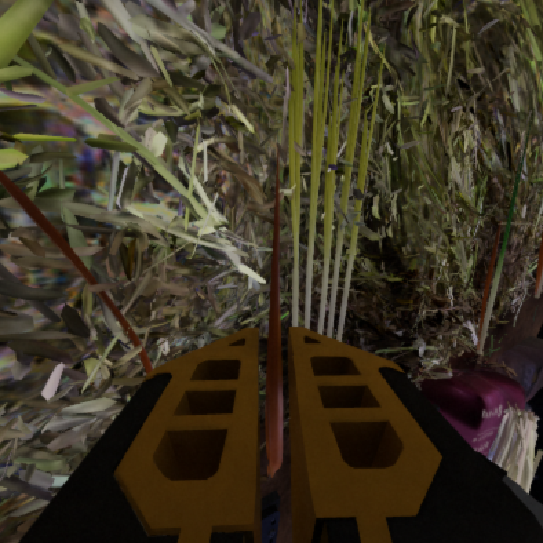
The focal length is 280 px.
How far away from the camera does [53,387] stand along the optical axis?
166 millimetres

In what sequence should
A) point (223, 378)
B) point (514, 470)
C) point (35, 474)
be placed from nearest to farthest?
point (223, 378), point (35, 474), point (514, 470)

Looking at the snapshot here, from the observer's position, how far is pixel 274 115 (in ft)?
0.902

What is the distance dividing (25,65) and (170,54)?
64 millimetres

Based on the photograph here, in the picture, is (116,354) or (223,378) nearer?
(223,378)

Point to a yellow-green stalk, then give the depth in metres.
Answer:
(330, 177), 0.319 metres

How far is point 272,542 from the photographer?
423 millimetres

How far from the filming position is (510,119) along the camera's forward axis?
18.35 inches

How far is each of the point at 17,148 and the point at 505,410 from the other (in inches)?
40.28

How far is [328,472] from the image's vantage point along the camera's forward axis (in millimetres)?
41

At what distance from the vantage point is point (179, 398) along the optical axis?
58 millimetres

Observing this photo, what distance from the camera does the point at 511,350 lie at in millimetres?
1164

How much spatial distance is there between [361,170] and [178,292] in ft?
0.876

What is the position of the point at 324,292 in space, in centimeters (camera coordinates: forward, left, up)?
(40.4, -7.6, -2.8)

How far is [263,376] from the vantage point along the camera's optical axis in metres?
0.486

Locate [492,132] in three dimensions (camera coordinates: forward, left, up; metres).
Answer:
(0.467, -0.381, 0.242)

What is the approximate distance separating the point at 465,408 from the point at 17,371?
82.7 cm

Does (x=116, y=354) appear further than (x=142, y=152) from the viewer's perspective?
Yes
